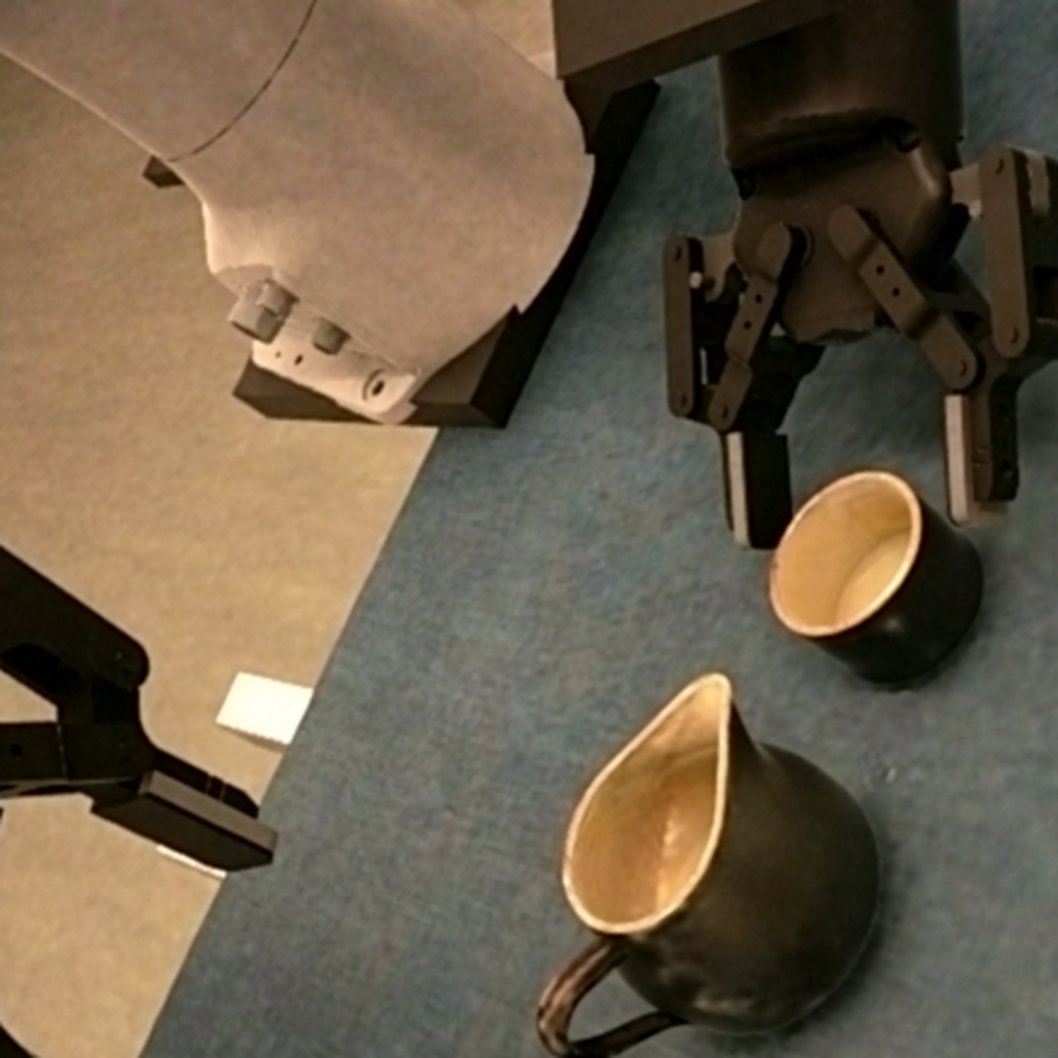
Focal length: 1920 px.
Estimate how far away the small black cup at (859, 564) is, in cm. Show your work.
Real size ≈ 6.7 cm
Edges: (797, 515), (958, 644)
Apparent size = sqrt((958 - 797)^2 + (644 - 515)^2) = 206 px
Depth = focal length * real size / apparent size = 1920 * 6.7 / 206 = 62.4 cm
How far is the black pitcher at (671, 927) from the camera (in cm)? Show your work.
Real size ≈ 11.6 cm
Edges: (548, 1051), (826, 773)
Apparent size = sqrt((826 - 548)^2 + (1051 - 773)^2) = 393 px
Depth = focal length * real size / apparent size = 1920 * 11.6 / 393 = 56.7 cm
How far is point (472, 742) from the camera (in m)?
0.750
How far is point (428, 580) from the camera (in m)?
0.814
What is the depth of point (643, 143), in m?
0.834
